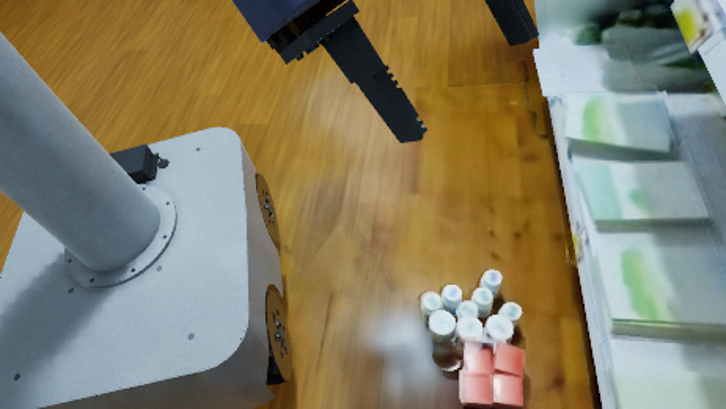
### The red carton @ x=472, y=383 is how far from the camera, in mm? Format: JSON
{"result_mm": 923}

### Ranking the point at x=271, y=376 and the point at x=571, y=121 by distance from the camera, which comes out farther? Format: JSON
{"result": "point at x=571, y=121"}

### Please report the distance between the lens and the point at x=150, y=183. (in mm) Format: JSON
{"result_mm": 1008}

### is the camera less than 2300 millimetres away from the point at x=579, y=68
Format: JSON
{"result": true}

### Compute the depth of the small white capped bottle @ x=492, y=329 in camera coordinates. (in mm) Format: JSON
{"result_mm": 962}

### Of the point at x=601, y=250 and the point at x=582, y=128, which lies nearer to the camera? Format: JSON
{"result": "point at x=601, y=250"}

